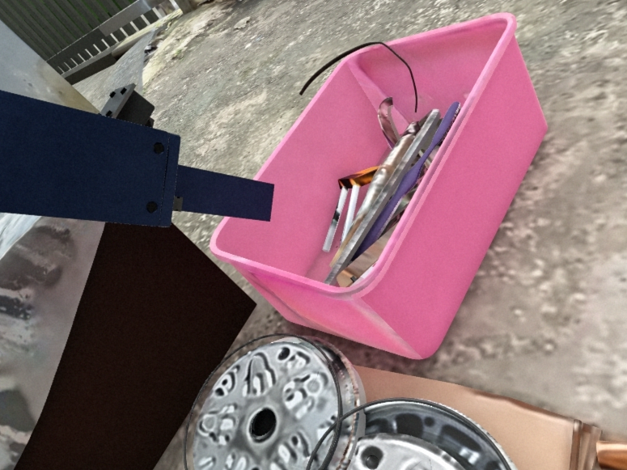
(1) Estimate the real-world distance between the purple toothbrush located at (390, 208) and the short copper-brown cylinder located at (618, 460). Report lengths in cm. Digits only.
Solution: 28.4
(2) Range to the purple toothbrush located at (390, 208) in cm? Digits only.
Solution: 47.5
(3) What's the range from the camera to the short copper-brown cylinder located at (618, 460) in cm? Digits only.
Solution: 25.3
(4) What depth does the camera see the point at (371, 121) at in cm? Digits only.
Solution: 57.6
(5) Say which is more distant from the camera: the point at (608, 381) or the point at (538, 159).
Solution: point at (538, 159)
